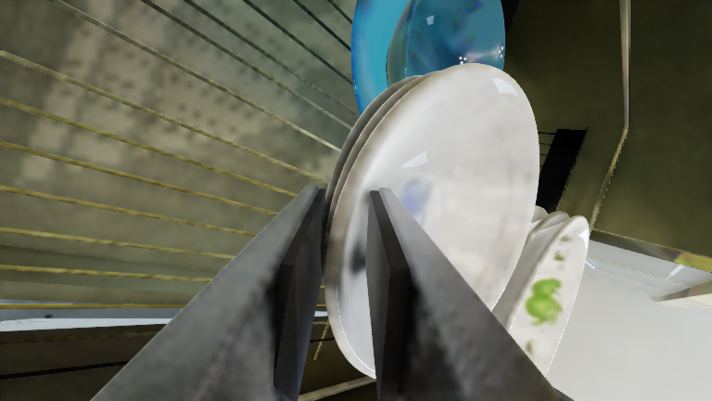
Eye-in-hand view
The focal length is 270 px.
Question: How far away does point [351, 277] sit from the point where this was shot? No need to be exact.
Answer: approximately 8 centimeters

Question: What's the depth to point [606, 127]? No need to be exact.
Answer: approximately 48 centimeters

Question: What is the true 3D distance from point [337, 51] to point [141, 121]? No need to be exact.
Answer: approximately 20 centimeters

